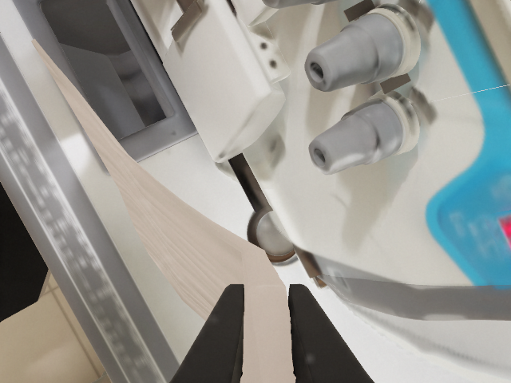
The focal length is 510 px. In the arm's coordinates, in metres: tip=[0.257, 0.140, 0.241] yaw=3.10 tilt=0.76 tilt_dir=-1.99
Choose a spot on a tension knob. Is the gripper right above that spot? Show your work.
Tension knob: pixel (341, 64)
Where the gripper would land: (131, 268)
Offset right in the image: about 0.049 m
Offset up in the image: about 0.076 m
Image right, in the arm's axes = (cos(yaw), sin(yaw)) = (cos(3.10), sin(3.10)) = (-0.999, 0.042)
Image up, in the arm's axes = (-sin(yaw), cos(yaw)) = (-0.042, -0.999)
Move = offset right * image right + offset up * image up = 0.049 * (-0.999, 0.042) + 0.076 * (-0.042, -0.999) = (-0.052, -0.074) m
Goal = tip + move = (0.257, 0.140) + (-0.052, -0.074) = (0.205, 0.066) m
Length of the move = sqrt((-0.052)^2 + (-0.074)^2) = 0.090 m
Lined up (within 0.02 m)? 0.090 >= 0.02, so no
